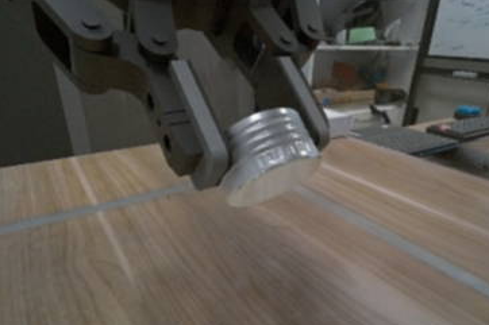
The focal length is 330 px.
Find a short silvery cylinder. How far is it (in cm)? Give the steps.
Position in the image: (264, 162)
Endpoints: (225, 174), (307, 133)
Apparent size = sqrt((307 - 225)^2 + (174 - 133)^2) = 92 px
Physical size ≈ 2.9 cm
Distance from the camera = focal length * physical size / apparent size = 330 * 2.9 / 92 = 10.4 cm
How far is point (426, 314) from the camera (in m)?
0.258
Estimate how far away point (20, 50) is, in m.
1.349
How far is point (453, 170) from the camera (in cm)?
53.9
